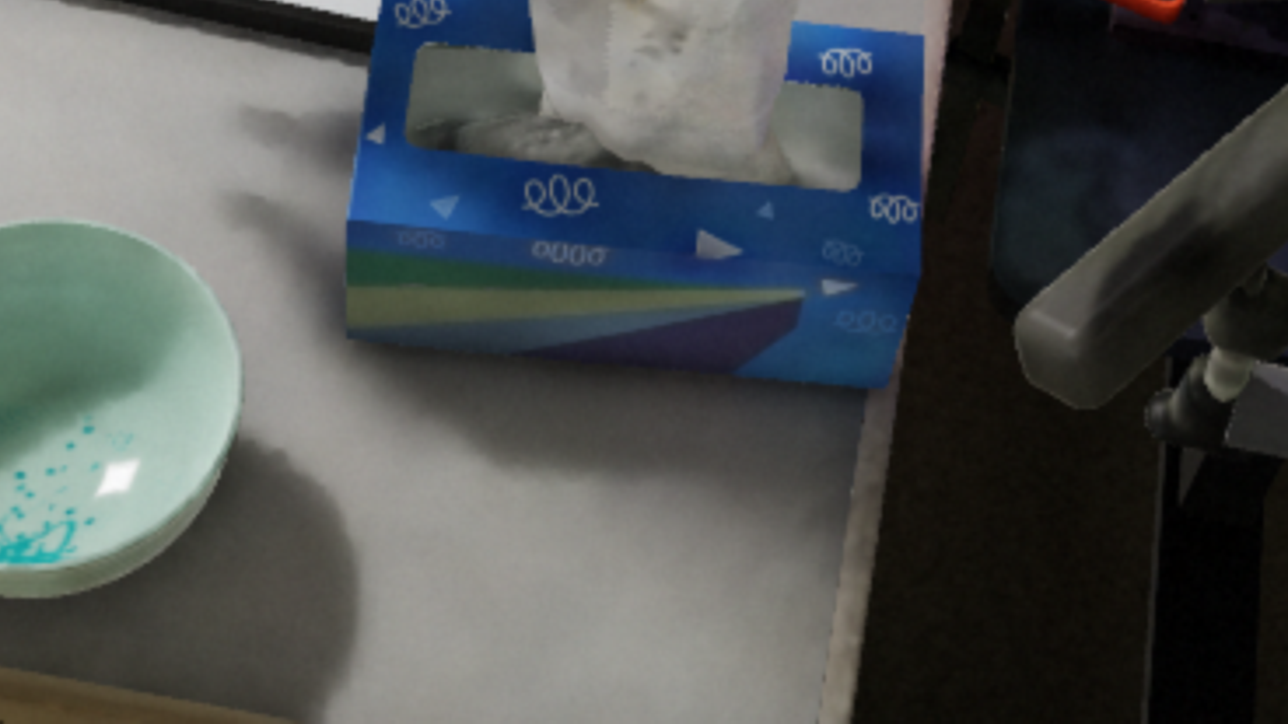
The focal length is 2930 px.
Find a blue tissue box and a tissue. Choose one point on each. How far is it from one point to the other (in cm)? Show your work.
Blue tissue box: at (754, 267), depth ≈ 115.1 cm
Tissue: at (680, 36), depth ≈ 113.5 cm
Gap in the image plane ≈ 9.5 cm
Depth gap = 115.1 − 113.5 = 1.6 cm
Total distance = √(gap in the image plane² + depth gap²) = √(9.5² + 1.6²) = 9.6 cm
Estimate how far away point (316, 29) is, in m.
1.28
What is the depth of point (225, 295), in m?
1.21
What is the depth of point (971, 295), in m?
2.16
